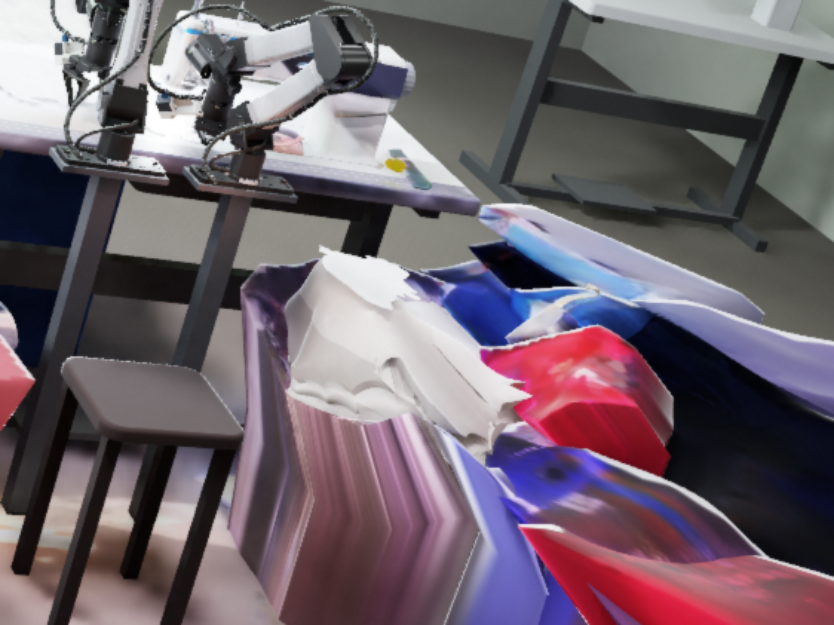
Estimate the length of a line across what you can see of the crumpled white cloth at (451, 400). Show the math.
Actual span ≈ 25.7 cm
Opposite edges: (390, 340), (488, 436)
Span in the image = √((488 − 390)² + (436 − 340)²) = 137 px
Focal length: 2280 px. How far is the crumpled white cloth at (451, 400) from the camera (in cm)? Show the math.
Distance = focal length × actual span ÷ span in the image = 2280 × 25.7 ÷ 137 = 427.7 cm
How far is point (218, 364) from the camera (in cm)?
546.1
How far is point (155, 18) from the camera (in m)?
4.160
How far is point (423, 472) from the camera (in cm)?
421.1
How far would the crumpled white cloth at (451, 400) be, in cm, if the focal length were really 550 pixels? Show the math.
Distance = focal length × actual span ÷ span in the image = 550 × 25.7 ÷ 137 = 103.2 cm
